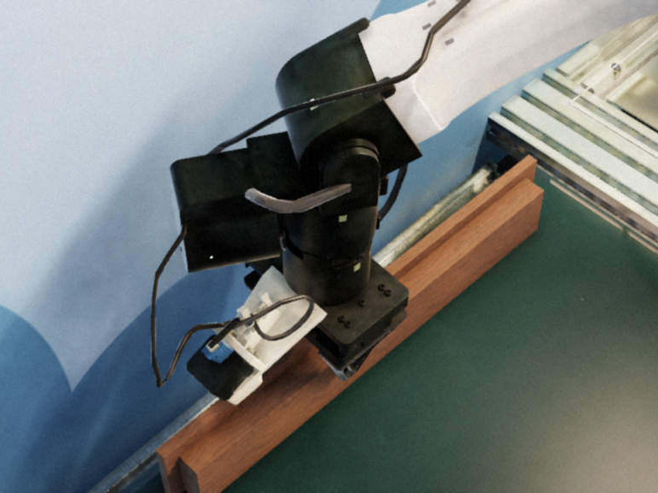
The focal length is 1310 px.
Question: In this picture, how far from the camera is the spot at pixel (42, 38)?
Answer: 70.1 centimeters

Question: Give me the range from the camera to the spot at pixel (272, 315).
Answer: 86.3 centimeters

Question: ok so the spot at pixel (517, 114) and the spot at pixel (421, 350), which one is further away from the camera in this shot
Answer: the spot at pixel (517, 114)

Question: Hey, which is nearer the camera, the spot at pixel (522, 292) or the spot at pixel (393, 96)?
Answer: the spot at pixel (393, 96)

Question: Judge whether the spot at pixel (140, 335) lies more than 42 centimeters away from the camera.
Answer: yes

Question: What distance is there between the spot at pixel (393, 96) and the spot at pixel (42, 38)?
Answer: 19.5 centimeters

